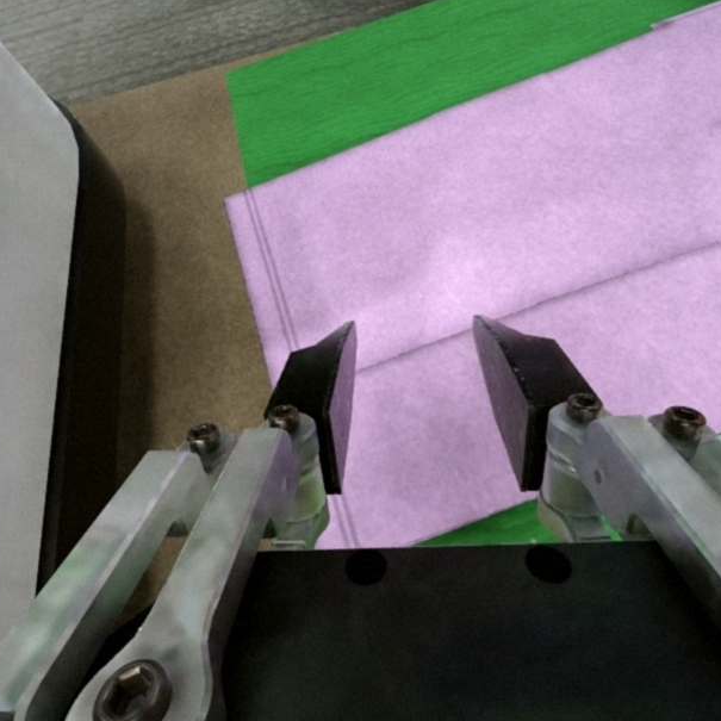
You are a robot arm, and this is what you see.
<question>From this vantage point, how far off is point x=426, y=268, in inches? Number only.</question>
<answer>9.3</answer>
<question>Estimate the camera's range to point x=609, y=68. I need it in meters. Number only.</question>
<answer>0.267</answer>
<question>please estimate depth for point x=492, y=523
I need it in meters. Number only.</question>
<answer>0.188</answer>
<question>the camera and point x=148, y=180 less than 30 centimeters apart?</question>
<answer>no</answer>
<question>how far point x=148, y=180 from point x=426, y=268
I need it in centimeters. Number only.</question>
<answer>34.3</answer>
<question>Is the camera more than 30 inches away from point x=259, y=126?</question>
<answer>no</answer>
